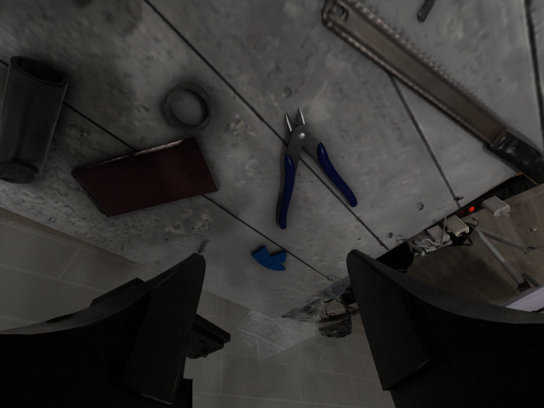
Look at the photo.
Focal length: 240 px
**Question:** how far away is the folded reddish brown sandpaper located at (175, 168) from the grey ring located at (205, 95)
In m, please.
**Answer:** 0.07 meters

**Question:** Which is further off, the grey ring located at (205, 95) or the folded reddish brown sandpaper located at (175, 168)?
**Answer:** the folded reddish brown sandpaper

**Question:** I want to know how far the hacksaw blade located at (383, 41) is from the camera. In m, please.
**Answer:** 0.17 meters

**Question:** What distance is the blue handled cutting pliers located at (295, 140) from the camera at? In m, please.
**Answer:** 0.20 meters

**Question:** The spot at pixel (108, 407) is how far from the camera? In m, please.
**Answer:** 0.07 meters

